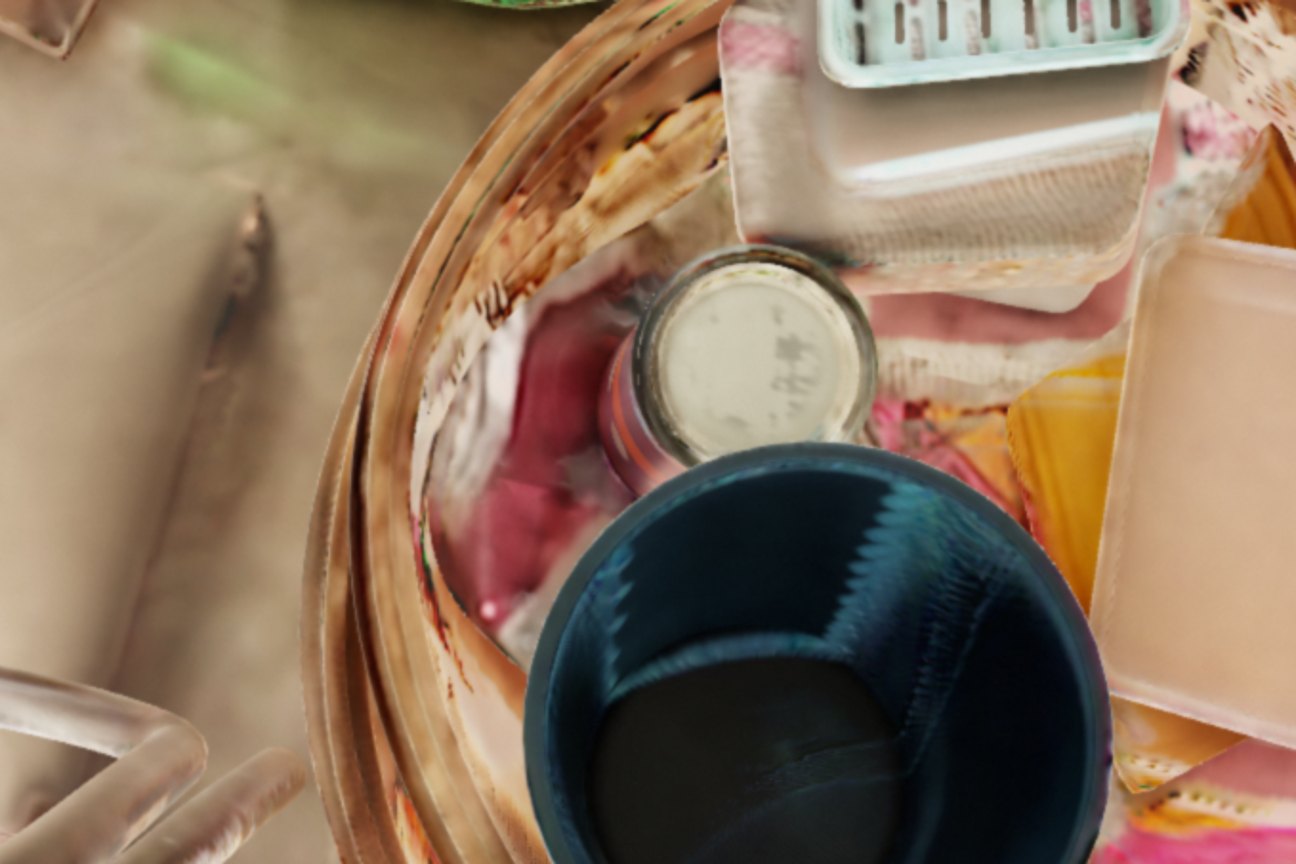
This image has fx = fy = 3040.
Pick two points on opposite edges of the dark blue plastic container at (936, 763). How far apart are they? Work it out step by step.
Physical size ≈ 20.1 cm
Opposite edges: (524, 691), (1108, 691)
Size in pixels = 1108 - 524 = 584 px
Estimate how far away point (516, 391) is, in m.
1.212
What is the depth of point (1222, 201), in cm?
121.8
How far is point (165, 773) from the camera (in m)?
0.950
